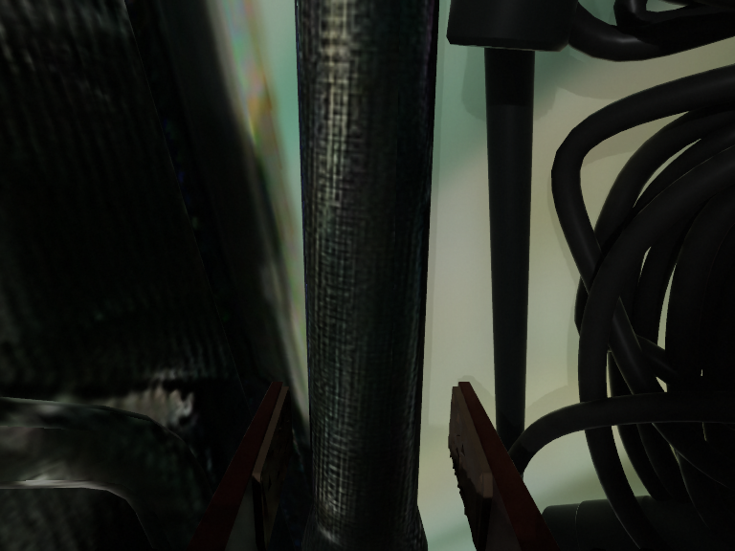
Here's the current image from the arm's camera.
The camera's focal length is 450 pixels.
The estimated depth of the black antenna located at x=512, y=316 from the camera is 12.4 centimeters.
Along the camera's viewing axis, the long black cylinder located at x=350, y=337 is 11.9 centimeters out.
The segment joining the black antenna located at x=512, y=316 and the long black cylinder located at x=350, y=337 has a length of 4.5 centimeters.
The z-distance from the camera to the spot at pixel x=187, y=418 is 14.7 centimeters.
